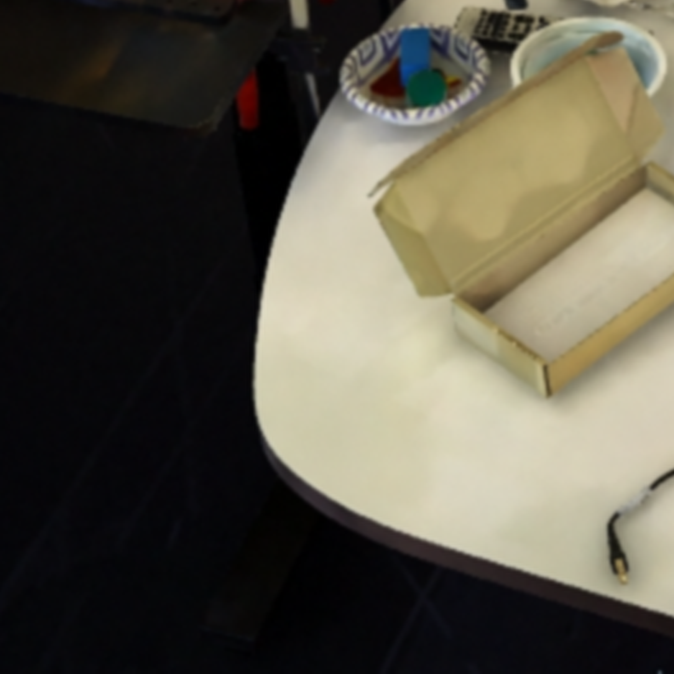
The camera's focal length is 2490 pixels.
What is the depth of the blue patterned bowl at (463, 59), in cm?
254.0
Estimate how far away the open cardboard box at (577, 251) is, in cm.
227.7
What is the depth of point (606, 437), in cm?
218.9
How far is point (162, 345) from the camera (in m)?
3.347
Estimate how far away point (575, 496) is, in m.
2.140
